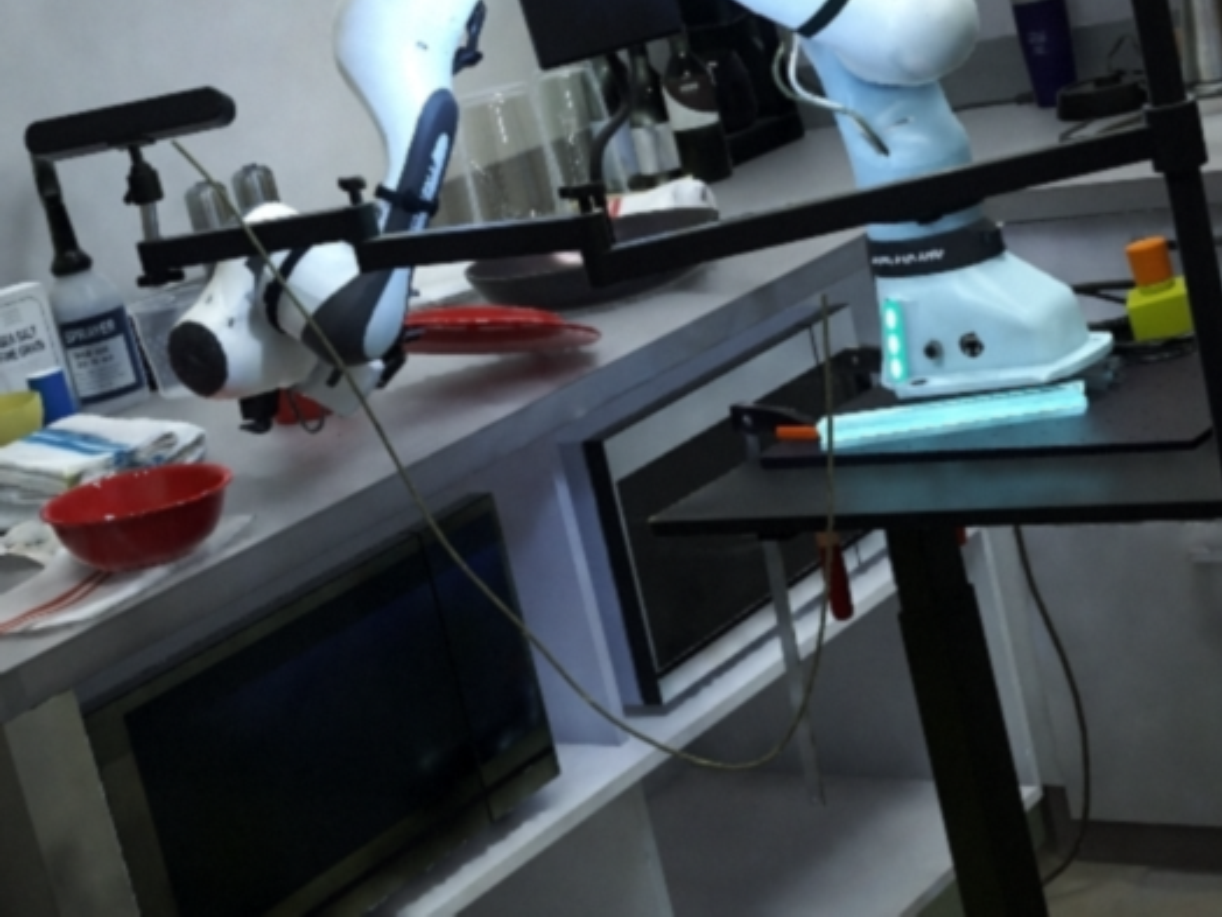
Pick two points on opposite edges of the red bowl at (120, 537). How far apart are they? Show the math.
Actual size ≈ 14.3 cm
Opposite edges: (56, 536), (223, 503)
Size in pixels = √((223 − 56)² + (536 − 503)²) = 170 px
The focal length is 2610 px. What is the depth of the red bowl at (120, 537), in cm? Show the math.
Distance = focal length × actual size ÷ size in pixels = 2610 × 14.3 ÷ 170 = 219.5 cm
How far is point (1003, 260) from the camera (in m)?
2.41
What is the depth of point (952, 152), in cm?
239.0
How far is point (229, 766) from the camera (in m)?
2.30
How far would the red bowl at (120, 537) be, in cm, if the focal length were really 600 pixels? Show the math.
Distance = focal length × actual size ÷ size in pixels = 600 × 14.3 ÷ 170 = 50.5 cm
